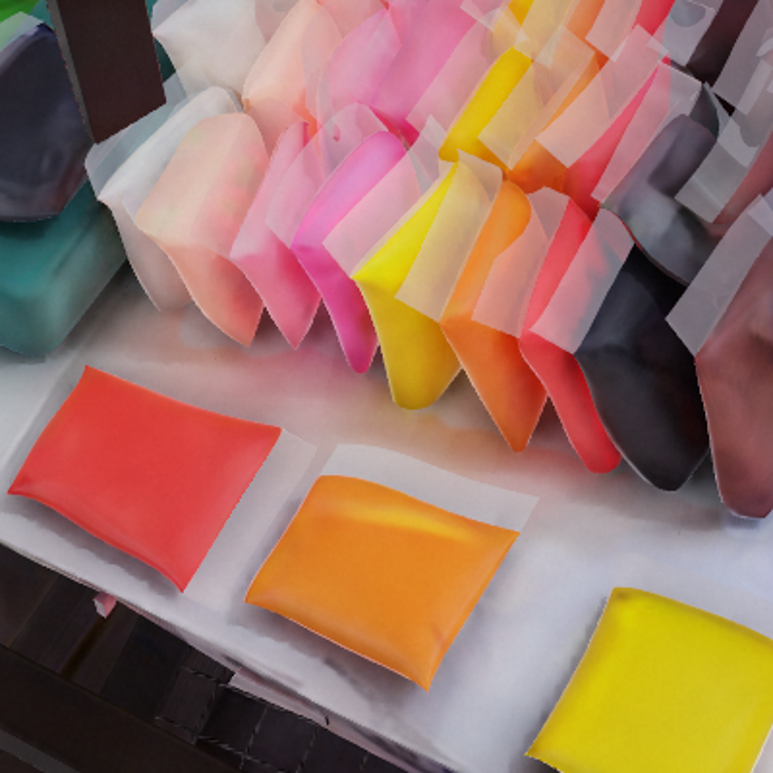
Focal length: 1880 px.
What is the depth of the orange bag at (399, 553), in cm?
51.9
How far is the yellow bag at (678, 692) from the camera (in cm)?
46.5
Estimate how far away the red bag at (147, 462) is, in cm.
55.4
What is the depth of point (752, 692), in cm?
48.0
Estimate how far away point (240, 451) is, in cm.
53.5
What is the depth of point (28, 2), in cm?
64.4
